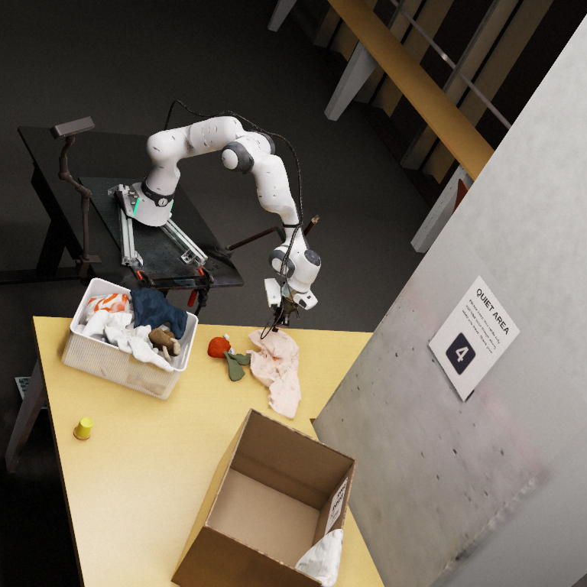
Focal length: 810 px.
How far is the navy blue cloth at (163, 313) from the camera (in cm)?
271.9
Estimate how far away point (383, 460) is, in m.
2.54
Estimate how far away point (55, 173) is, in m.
3.22
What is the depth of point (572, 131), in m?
2.01
